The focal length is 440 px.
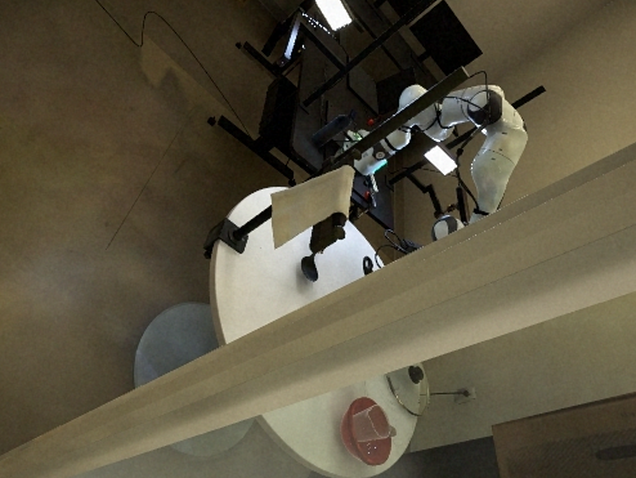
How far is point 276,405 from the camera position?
540 millimetres

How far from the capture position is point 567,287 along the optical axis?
342 mm

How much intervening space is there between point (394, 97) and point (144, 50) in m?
1.42

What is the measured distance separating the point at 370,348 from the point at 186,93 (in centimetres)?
243.7

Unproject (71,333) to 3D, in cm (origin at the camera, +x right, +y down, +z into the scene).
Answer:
(-84.1, 31.9, 150.3)

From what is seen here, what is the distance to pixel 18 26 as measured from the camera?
73.48 inches

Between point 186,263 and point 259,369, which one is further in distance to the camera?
point 186,263

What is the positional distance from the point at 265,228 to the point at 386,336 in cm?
96.6

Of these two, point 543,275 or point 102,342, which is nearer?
point 543,275

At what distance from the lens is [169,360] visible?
170.5cm

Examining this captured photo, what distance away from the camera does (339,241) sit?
1627 mm

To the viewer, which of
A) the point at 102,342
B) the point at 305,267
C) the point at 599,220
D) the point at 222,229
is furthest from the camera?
the point at 102,342

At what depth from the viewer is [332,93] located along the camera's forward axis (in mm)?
2075

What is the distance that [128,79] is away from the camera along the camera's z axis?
87.52 inches

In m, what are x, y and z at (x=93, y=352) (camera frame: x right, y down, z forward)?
(-0.778, 0.390, 1.531)

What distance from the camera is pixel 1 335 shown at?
134.9 cm

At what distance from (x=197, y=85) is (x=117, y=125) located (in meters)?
0.75

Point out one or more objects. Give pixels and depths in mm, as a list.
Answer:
- dark bottle (319,137): 1677 mm
